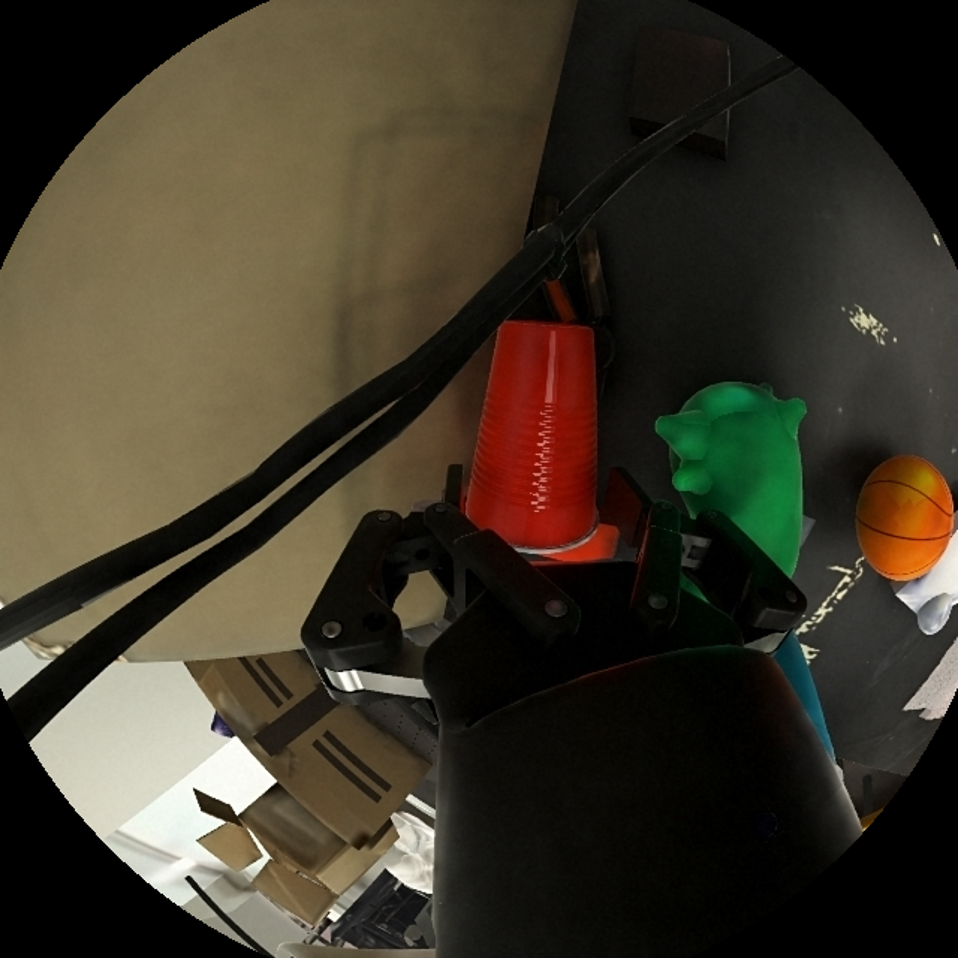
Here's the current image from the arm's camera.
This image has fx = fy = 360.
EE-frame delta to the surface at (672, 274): 7.1 cm to the right, 10.6 cm up and 1.9 cm forward
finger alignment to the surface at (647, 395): 6.4 cm to the right and 3.8 cm up
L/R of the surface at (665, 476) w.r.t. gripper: right
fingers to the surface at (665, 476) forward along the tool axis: 1.2 cm
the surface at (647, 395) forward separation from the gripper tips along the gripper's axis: 2.2 cm
